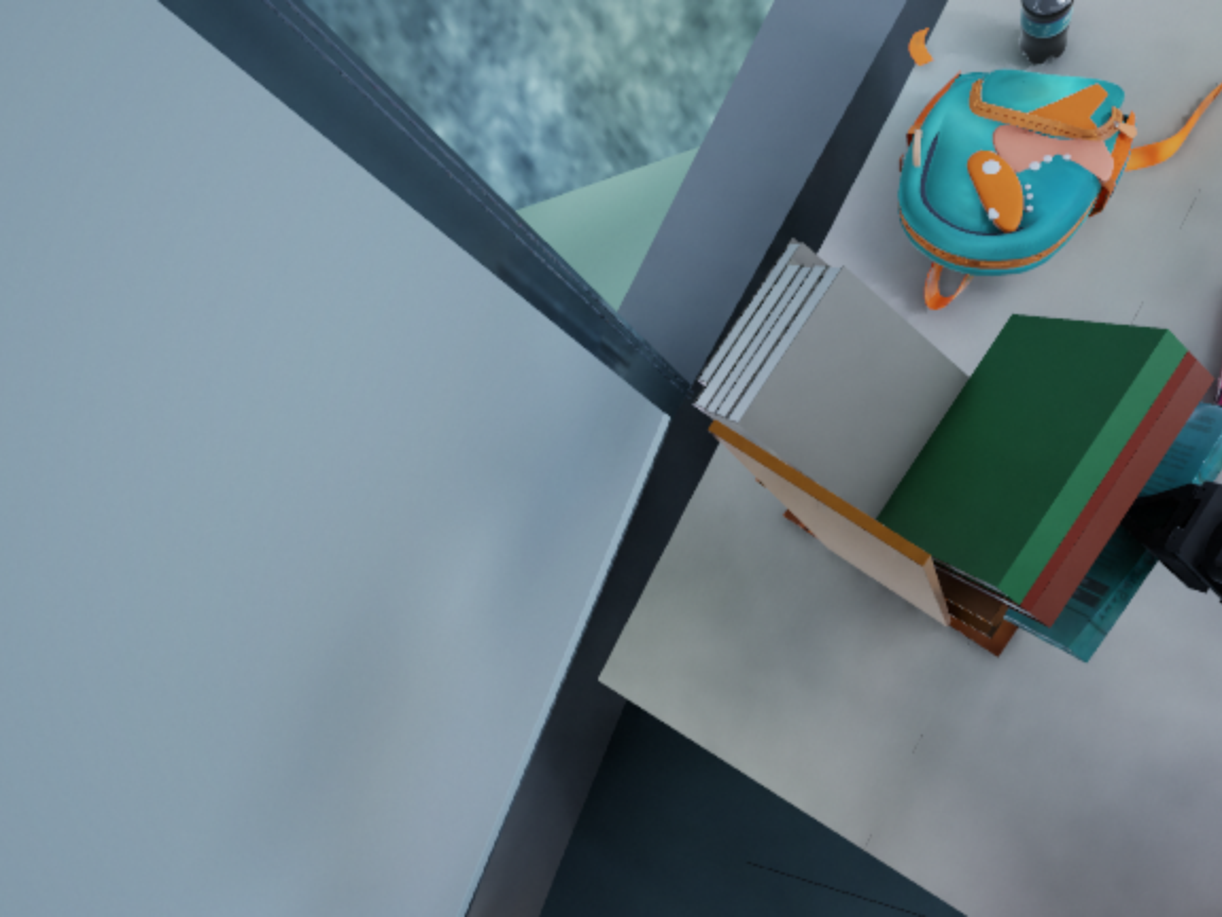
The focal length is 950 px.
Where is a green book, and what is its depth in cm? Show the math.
Pixel: (1057, 444)
Opposite edges: (944, 567), (1106, 323)
Size in the image = sqrt((1106 - 944)**2 + (567 - 323)**2) = 293 px
True size ~ 23.6 cm
Distance = focal length * true size / size in the image = 950 * 23.6 / 293 = 76.5 cm
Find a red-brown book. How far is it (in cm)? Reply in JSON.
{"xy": [1087, 514], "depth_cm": 71.9}
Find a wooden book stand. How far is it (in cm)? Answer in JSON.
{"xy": [860, 527], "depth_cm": 60.5}
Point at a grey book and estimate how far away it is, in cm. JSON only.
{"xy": [817, 391], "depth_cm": 81.0}
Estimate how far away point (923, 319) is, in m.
1.223
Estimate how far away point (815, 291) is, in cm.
81.1
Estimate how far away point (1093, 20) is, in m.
1.231
